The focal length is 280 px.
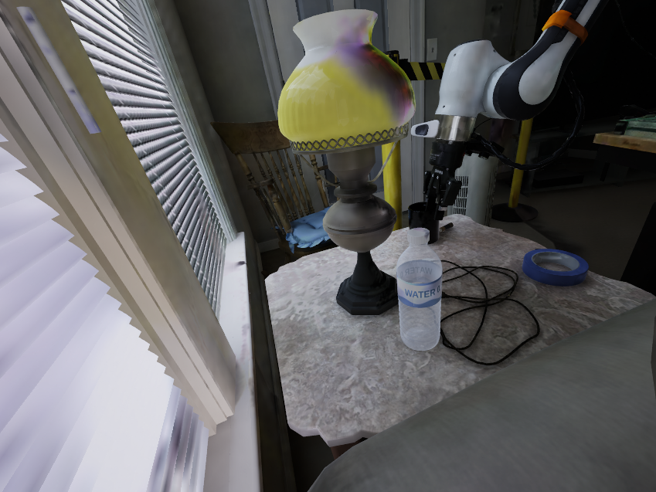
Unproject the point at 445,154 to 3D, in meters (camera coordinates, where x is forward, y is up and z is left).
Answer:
(0.601, 0.200, -0.263)

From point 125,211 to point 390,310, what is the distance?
0.422m

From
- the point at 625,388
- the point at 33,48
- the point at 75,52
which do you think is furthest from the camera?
the point at 75,52

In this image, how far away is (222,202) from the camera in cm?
105.7

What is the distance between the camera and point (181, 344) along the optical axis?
14.39 inches

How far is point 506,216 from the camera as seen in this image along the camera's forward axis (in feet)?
6.485

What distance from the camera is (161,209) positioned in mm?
418

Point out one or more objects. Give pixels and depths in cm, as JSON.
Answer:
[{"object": "wooden chair", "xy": [245, 136], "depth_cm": 139.9}, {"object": "water bottle", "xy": [423, 327], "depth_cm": 39.1}, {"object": "blue tape roll", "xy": [533, 257], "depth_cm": 55.0}, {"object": "barrier pole", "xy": [518, 214], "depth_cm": 195.0}, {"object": "yellow glass lamp shade", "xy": [334, 91], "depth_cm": 33.8}, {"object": "black cable", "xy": [487, 299], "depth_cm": 47.3}]

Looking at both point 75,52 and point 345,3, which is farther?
point 345,3

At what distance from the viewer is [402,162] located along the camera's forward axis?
2.258 m

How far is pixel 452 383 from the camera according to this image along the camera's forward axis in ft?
1.177

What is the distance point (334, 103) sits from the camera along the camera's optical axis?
0.340 meters

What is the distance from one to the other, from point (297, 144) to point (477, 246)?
0.522 metres

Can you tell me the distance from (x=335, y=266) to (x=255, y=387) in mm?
331

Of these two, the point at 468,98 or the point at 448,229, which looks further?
the point at 448,229

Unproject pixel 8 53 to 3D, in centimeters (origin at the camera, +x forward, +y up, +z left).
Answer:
(24.1, 14.0, 23.3)

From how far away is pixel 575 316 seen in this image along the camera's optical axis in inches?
16.41

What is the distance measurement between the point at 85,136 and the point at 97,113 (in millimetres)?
57
